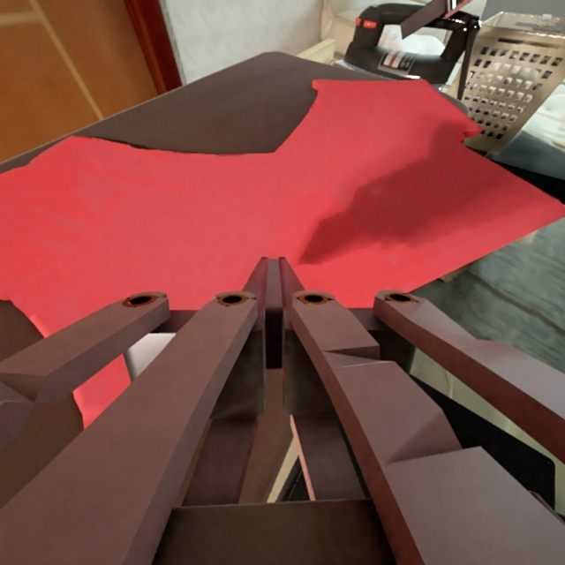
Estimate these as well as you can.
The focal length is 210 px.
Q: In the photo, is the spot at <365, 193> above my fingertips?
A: Yes
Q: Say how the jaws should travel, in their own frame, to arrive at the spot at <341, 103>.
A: 8.8 centimetres to the right, 15.8 centimetres up and 22.5 centimetres forward
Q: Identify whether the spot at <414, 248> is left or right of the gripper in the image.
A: Right
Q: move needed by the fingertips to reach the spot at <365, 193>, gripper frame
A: 8.0 centimetres to the right, 4.5 centimetres up and 9.2 centimetres forward
